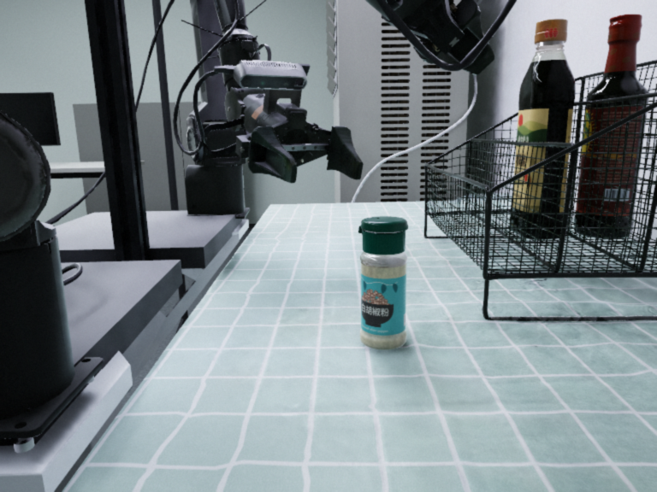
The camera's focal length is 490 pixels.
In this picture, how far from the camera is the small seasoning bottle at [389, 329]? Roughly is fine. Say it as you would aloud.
Thirty-eight centimetres
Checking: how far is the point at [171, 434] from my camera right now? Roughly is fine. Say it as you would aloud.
Twenty-nine centimetres
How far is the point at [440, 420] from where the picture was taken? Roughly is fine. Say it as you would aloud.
Twenty-nine centimetres
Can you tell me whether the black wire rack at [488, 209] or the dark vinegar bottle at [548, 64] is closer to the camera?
The black wire rack
